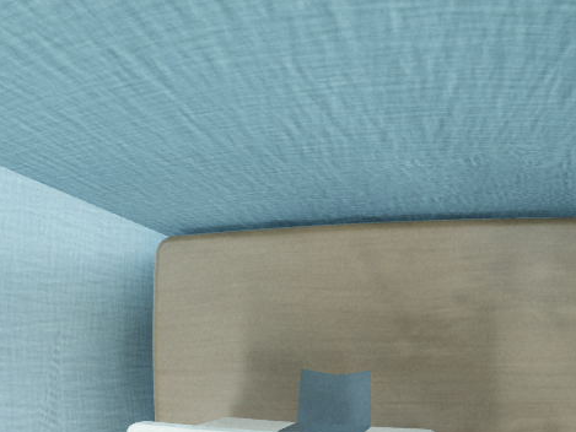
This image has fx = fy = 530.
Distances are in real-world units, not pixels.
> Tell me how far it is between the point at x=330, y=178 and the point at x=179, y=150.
Approx. 81 millimeters.
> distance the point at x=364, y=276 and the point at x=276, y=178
Approx. 88 millimeters.
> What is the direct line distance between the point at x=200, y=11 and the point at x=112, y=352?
Approx. 300 millimeters.
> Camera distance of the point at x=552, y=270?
Approx. 287 millimeters.
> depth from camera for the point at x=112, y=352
Approx. 374 millimeters.
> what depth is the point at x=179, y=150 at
Approx. 237 millimeters.
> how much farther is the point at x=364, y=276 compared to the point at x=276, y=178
Approx. 43 millimeters.
